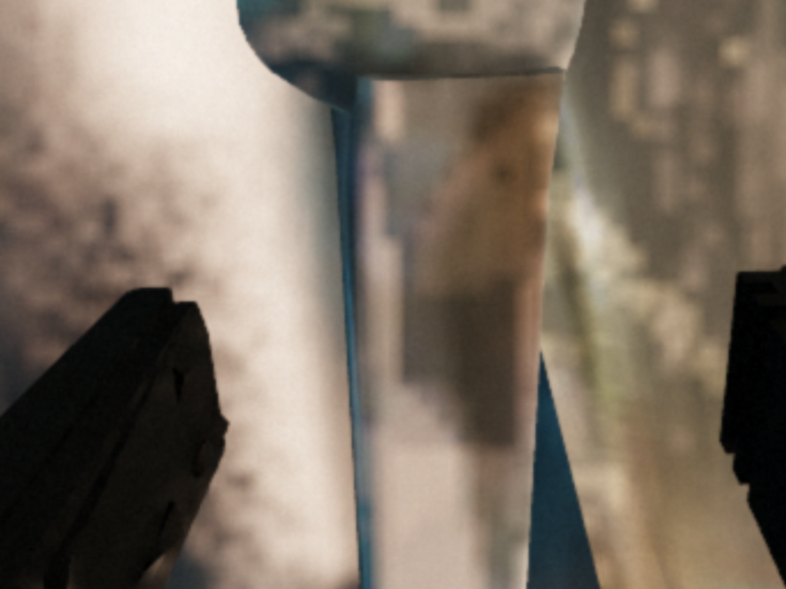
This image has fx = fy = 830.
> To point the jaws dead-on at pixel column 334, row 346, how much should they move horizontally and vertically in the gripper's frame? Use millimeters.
Left 21 mm / down 24 mm.
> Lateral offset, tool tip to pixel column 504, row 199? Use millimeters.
Right 3 mm.
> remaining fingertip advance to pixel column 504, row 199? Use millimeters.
21 mm.
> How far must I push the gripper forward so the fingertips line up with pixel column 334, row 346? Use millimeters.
47 mm.
